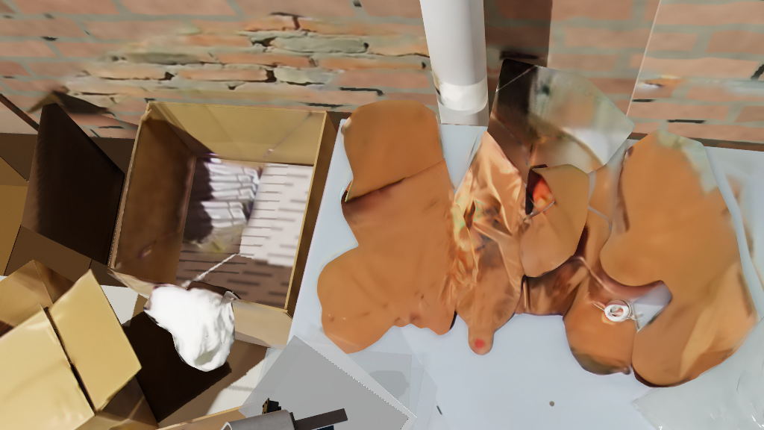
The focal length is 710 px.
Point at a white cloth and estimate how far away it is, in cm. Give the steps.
Location: (204, 350)
Edge pixels: (177, 351), (206, 283)
Span in pixels = √((206 − 177)² + (351 − 283)²) = 74 px
Actual span ≈ 15.1 cm
Depth = focal length × actual span ÷ span in pixels = 710 × 15.1 ÷ 74 = 144.9 cm
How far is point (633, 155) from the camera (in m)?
1.249
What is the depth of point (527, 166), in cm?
128.9
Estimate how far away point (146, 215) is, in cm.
166.9
